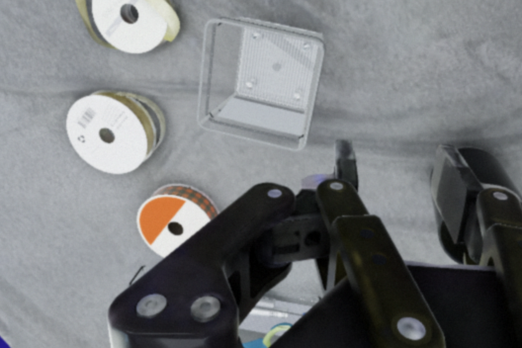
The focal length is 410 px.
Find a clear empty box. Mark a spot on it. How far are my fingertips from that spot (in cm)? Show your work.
Where the fingertips would meet: pixel (394, 164), depth ≈ 17.2 cm
Clear empty box: pixel (243, 75), depth ≈ 42.5 cm
Forward = object depth − fingertip depth = 42.5 − 17.2 = 25.3 cm
Right of the fingertips ≈ -10.7 cm
Down from the fingertips ≈ -6.2 cm
Distance = √(forward² + right² + down²) = √(25.3² + (-10.7)² + (-6.2)²) = 28.2 cm
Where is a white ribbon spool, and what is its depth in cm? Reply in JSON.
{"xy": [162, 16], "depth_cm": 41.9}
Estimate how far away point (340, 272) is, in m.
0.102
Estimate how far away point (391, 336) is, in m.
0.069
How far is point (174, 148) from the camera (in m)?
0.498
